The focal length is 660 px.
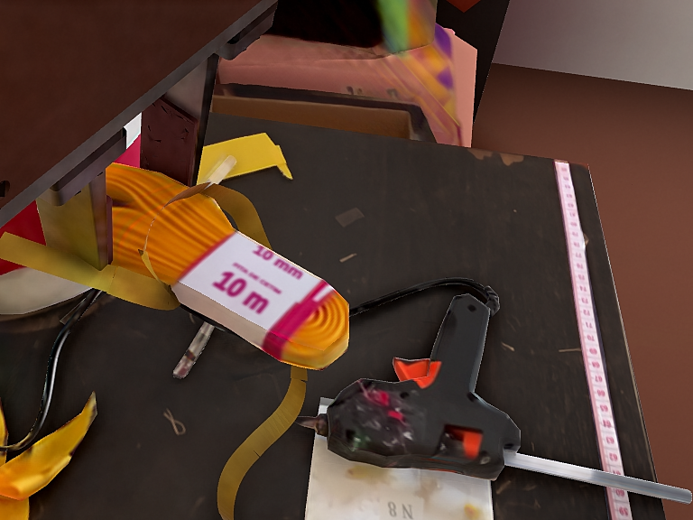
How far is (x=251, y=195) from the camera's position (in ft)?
1.56

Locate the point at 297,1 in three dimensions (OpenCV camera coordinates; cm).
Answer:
(-8.5, -44.6, 114.7)

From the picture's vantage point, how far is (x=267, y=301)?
21.7 cm

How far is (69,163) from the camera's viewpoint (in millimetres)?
143

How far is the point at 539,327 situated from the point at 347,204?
0.16 metres

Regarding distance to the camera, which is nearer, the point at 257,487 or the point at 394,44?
the point at 257,487

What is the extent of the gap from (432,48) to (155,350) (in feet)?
3.13

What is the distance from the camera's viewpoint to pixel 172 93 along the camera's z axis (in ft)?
0.73

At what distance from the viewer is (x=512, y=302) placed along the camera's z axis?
0.43m

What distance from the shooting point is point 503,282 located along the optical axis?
0.44 metres

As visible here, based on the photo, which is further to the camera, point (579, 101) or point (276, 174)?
point (579, 101)

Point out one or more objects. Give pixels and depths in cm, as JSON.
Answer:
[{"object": "thin yellow ribbon", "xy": [58, 264], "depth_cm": 21.3}, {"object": "black glue gun", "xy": [443, 418], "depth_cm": 34.7}, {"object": "pink measuring tape", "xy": [602, 385], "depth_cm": 39.7}, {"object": "glue gun cord", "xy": [54, 357], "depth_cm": 36.1}, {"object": "yellow bow", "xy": [21, 469], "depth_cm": 31.8}, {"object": "thin pinkish stick", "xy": [187, 365], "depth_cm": 37.7}]

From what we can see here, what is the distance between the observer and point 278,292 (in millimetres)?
219

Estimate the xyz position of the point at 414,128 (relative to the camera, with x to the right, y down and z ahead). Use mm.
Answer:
(106, -205, 1038)

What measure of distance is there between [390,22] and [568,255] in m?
0.84

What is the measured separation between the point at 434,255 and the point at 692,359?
1120mm

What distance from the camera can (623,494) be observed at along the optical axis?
353 mm

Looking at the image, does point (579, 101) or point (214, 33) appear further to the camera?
point (579, 101)
